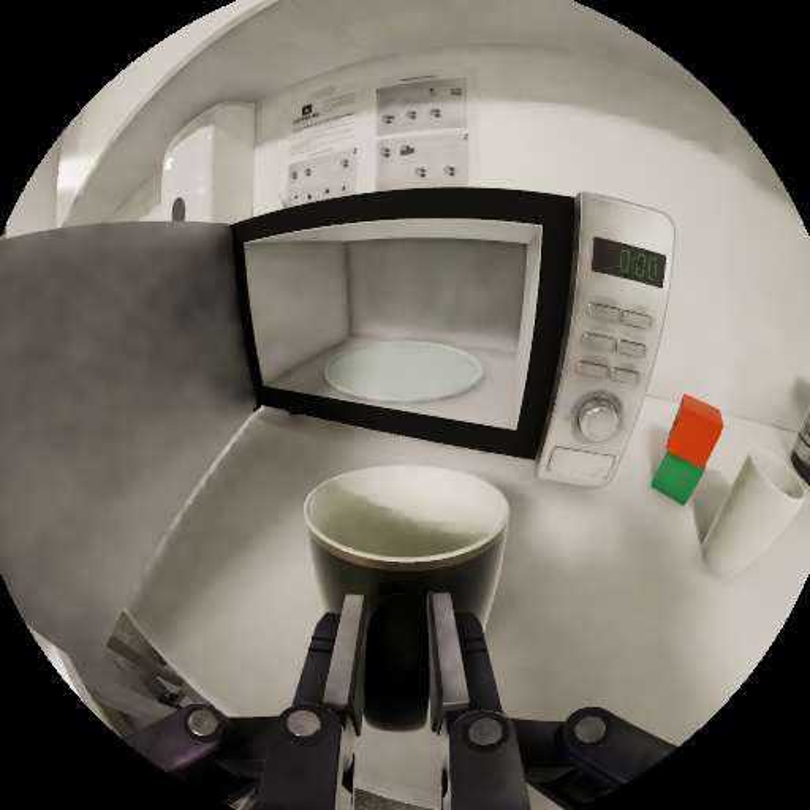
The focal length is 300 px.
**Question:** What's the fingertip-to-target distance if the target is the grey microwave oven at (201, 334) (m)?
**Answer:** 0.290 metres.

**Question:** what's the side-to-side gap from the fingers to the microwave glass plate at (423, 378)
(Unit: m)
**Answer:** 0.023 metres right.

**Question:** With depth held fixed, what translation aligns the gripper with the red block at (685, 440) (m)?
**Answer:** 0.273 metres right, then 0.008 metres up.

**Question:** My hand camera: how far up or down to the microwave glass plate at (423, 378) from my aim (m)?
**Answer:** 0.050 metres up.

**Question:** What is the lateral distance, with direction, from the gripper tips to the white cup (m)?
**Answer:** 0.264 metres right.

**Question:** What is the projected distance from the fingertips to the green block at (681, 488) along the approach direction (m)?
**Answer:** 0.134 metres.

**Question:** Gripper needs to go left or right to reach the green block at (681, 488)?
**Answer:** Right.

